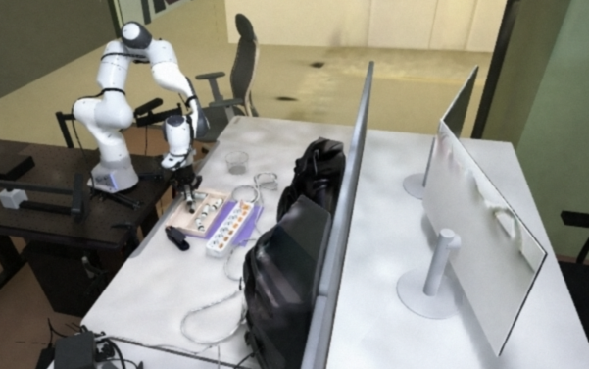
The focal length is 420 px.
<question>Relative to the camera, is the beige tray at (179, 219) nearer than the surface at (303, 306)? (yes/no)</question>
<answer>no</answer>
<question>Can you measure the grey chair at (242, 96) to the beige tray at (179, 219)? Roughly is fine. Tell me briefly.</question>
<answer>Between the grey chair at (242, 96) and the beige tray at (179, 219), the distance is 1.7 m.</answer>
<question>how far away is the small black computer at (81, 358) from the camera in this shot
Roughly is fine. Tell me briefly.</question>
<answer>Along the camera's viewing axis, the small black computer at (81, 358) is 1.2 m out.</answer>
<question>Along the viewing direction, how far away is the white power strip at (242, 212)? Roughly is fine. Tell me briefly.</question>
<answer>From the lens, the white power strip at (242, 212) is about 1.7 m away.</answer>
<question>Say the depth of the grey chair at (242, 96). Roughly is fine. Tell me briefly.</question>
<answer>In camera coordinates, the grey chair at (242, 96) has a depth of 3.3 m.</answer>
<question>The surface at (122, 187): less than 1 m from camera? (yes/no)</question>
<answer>no</answer>
